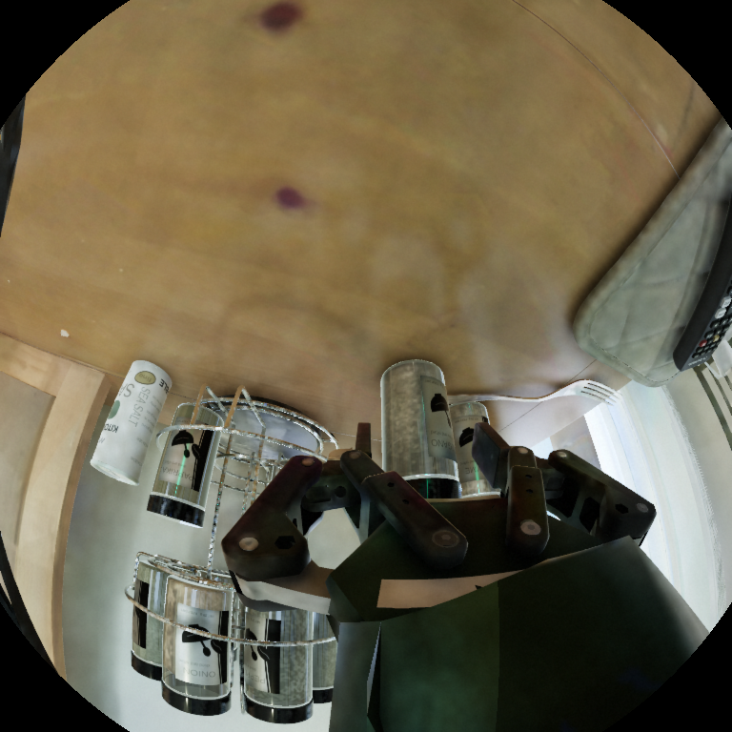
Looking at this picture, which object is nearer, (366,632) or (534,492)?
(366,632)

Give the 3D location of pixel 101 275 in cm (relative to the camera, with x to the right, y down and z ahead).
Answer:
(-16.1, -5.5, 12.7)

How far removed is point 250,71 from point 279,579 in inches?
6.26

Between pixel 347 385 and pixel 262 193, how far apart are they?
0.458ft

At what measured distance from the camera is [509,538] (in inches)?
2.50

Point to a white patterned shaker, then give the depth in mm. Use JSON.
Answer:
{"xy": [135, 421], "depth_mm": 165}

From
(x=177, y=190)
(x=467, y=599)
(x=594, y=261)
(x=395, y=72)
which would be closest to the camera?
(x=467, y=599)

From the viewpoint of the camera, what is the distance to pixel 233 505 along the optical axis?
0.294 meters

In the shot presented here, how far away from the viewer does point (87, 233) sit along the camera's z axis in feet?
0.339

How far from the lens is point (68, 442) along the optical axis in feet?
0.525

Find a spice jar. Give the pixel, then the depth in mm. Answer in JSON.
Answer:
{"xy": [406, 405], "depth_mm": 166}

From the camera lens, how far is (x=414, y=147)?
0.295 feet

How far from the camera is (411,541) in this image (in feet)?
0.219

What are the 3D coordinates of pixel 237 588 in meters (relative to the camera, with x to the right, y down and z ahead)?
(-0.037, 0.064, 0.064)

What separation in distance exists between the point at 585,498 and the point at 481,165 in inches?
5.37

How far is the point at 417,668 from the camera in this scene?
24mm

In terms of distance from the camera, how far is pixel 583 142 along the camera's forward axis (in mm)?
75

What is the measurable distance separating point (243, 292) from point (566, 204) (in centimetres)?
16.4

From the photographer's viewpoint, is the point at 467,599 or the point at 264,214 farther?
the point at 264,214
